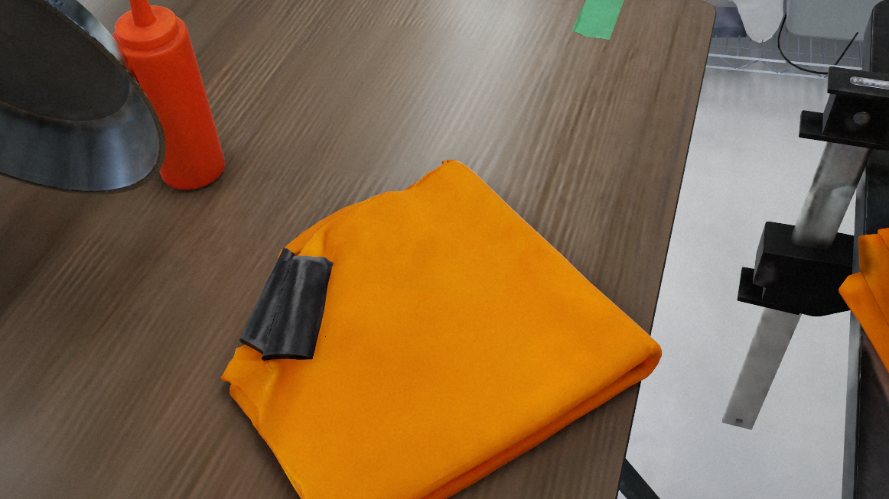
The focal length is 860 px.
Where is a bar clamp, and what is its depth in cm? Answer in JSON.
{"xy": [805, 254], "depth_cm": 41.4}
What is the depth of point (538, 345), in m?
0.343
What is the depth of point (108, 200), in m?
0.449
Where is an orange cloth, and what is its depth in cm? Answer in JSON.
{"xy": [373, 429], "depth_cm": 32.4}
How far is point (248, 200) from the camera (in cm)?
44.2
